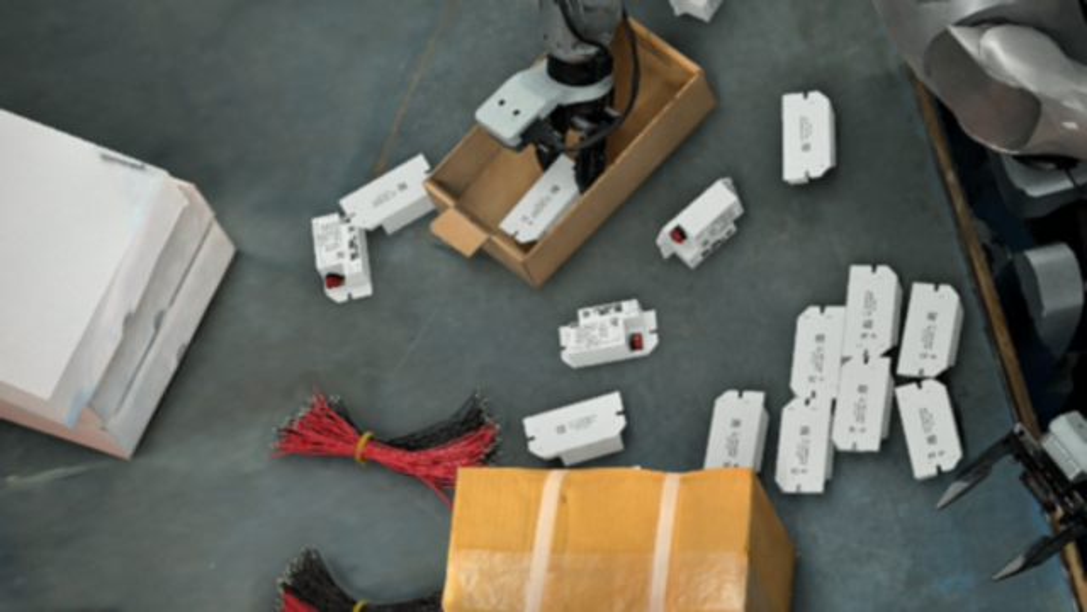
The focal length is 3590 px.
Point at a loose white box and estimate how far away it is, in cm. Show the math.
Position in the image: (811, 135)
Edges: (783, 137), (833, 137)
Span in pixels = 833 - 783 = 50 px
Physical span ≈ 4.3 cm
Depth = focal length × physical span / span in pixels = 3590 × 4.3 / 50 = 308.7 cm
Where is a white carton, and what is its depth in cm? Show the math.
Position in the image: (197, 218)
Edges: (102, 426), (196, 187)
Span in pixels = √((196 - 102)² + (426 - 187)²) = 257 px
Physical span ≈ 22.0 cm
Depth = focal length × physical span / span in pixels = 3590 × 22.0 / 257 = 307.3 cm
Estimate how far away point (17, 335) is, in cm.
297.1
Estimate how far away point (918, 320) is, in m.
2.92
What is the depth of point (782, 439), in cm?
290.0
